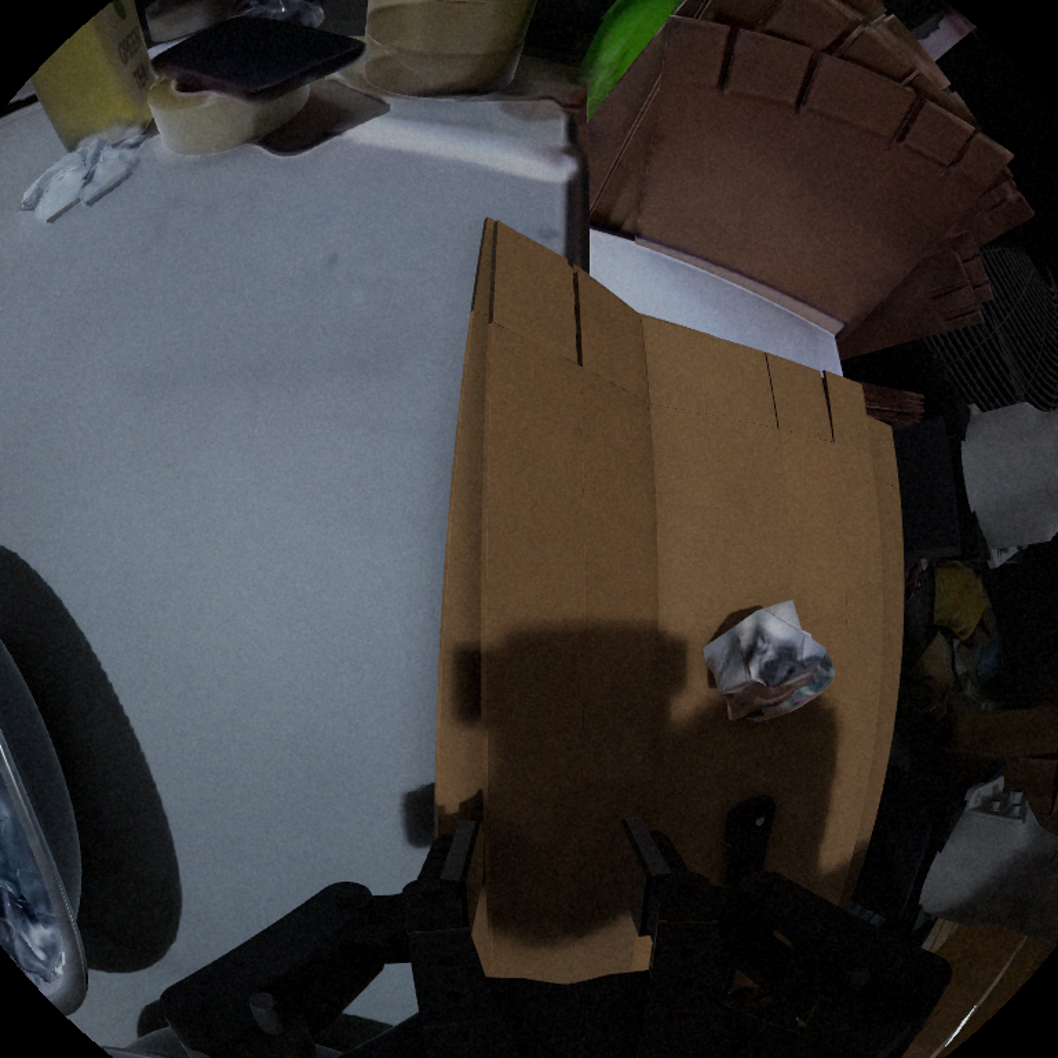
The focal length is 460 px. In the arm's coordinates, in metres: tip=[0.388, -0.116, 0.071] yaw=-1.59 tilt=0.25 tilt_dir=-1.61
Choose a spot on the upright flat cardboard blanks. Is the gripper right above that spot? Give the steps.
Upright flat cardboard blanks: pixel (847, 159)
Going straight down, the gripper lands at: (525, 809)
Offset right in the picture ≈ 0.208 m
Offset up in the picture ≈ 0.356 m
Picture right, in the arm's axes = (cos(yaw), sin(yaw)) = (cos(-1.59), sin(-1.59)) = (-0.019, -1.000)
Picture up, in the arm's axes = (-sin(yaw), cos(yaw)) = (1.000, -0.019)
Move = offset right × picture right + offset up × picture up = 0.208 × (-0.019, -1.000) + 0.356 × (1.000, -0.019) = (0.352, -0.215) m
Target = tip + move = (0.388, -0.116) + (0.352, -0.215) = (0.740, -0.331) m
Distance to move = √(0.352² + (-0.215)²) = 0.412 m
Lined up (within 0.02 m)? 0.412 ≥ 0.02, so no
